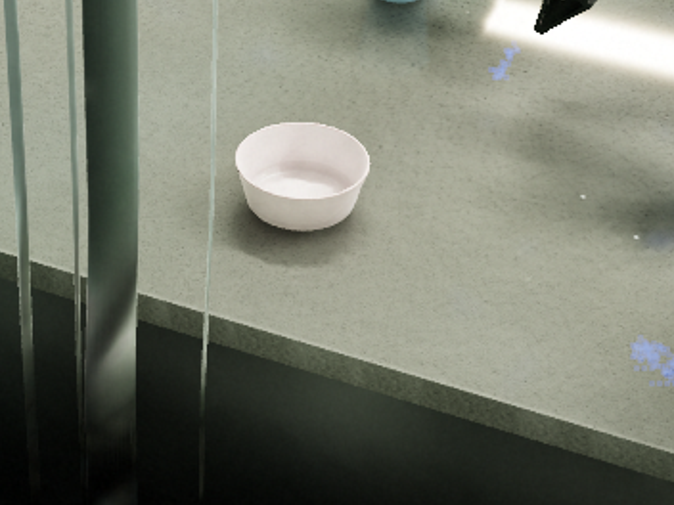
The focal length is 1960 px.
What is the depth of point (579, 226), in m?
1.806
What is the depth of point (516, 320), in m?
1.691
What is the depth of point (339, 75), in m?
1.994
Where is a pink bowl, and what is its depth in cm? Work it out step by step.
Location: (276, 188)
Edges: (239, 176), (365, 176)
Apparent size = 365 - 239 = 126 px
Real size ~ 12.0 cm
Distance = focal length * real size / apparent size = 1960 * 12.0 / 126 = 186.7 cm
